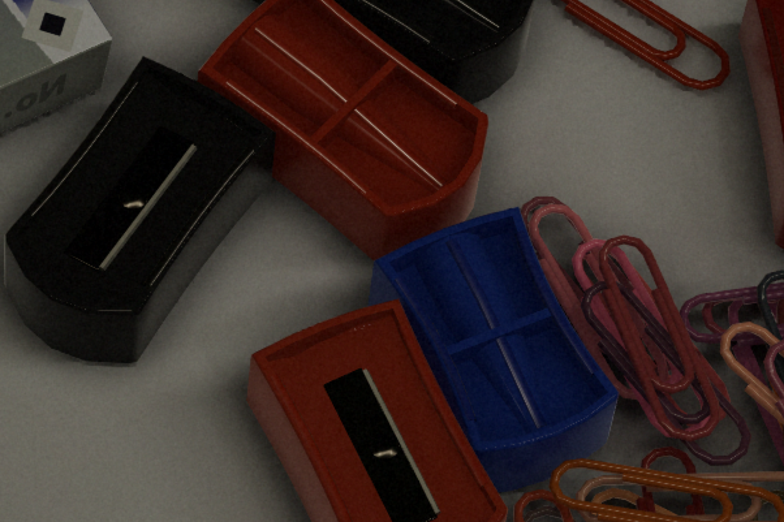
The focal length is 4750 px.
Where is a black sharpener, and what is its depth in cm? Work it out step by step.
Location: (121, 182)
Edge pixels: (40, 339), (222, 95)
Size in pixels = sqrt((222 - 40)^2 + (339 - 95)^2) = 304 px
True size ≈ 3.8 cm
Distance = focal length * true size / size in pixels = 4750 * 3.8 / 304 = 59.4 cm
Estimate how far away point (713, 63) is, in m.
0.622
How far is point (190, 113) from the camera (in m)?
0.600
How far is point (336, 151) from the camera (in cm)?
60.0
